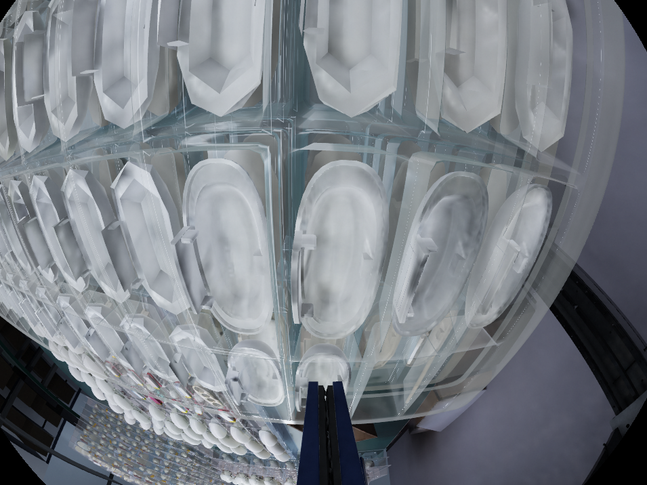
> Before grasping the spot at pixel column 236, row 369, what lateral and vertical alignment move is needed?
Approximately 4.0 cm left and 0.5 cm up.
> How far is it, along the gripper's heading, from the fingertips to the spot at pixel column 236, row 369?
Roughly 1.6 cm ahead of the tips.
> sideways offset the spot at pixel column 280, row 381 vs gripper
2.0 cm left, roughly.
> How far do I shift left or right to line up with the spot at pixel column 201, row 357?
Around 6.7 cm left.
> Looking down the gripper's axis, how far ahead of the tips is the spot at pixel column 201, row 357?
Something like 3.2 cm.
